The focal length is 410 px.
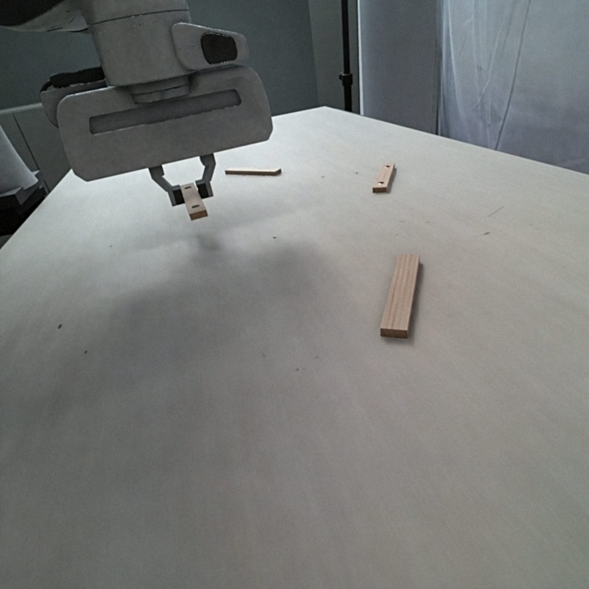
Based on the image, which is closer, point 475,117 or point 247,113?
point 247,113

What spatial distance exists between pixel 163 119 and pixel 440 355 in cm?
32.8

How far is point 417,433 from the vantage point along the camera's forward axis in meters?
0.205

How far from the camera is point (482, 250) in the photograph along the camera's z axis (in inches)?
13.81

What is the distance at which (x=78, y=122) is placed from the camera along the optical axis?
0.364 meters

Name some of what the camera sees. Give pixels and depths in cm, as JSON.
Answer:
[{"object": "plain wooden stick", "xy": [408, 275], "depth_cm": 32.0}]

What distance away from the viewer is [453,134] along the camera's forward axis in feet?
3.221

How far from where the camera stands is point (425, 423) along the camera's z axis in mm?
209

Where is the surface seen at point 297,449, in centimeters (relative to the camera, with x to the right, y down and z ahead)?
(0.2, 7.9, 20.7)

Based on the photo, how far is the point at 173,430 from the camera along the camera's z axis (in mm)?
230

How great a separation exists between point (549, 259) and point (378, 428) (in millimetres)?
218

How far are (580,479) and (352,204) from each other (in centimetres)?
37.2

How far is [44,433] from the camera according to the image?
0.242 meters

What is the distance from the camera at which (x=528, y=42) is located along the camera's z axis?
623 mm

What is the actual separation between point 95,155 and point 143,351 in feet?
0.677

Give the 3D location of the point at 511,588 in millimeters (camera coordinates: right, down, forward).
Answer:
(77, 105, 145)

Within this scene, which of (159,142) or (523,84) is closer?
(159,142)

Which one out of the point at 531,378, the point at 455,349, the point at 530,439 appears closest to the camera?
the point at 530,439
